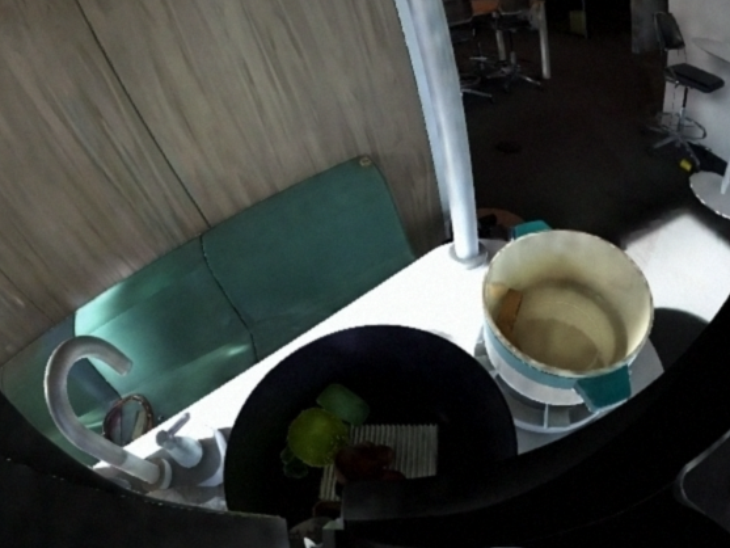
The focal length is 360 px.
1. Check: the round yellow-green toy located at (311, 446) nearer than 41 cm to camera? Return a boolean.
True
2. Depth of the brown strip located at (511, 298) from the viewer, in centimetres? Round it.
27
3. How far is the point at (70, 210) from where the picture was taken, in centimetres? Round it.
107
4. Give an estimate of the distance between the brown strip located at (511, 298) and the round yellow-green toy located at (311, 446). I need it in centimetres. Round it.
19
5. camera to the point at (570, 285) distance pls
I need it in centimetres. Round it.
28
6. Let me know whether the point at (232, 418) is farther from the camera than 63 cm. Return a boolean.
False
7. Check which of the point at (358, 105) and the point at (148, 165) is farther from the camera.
point at (358, 105)
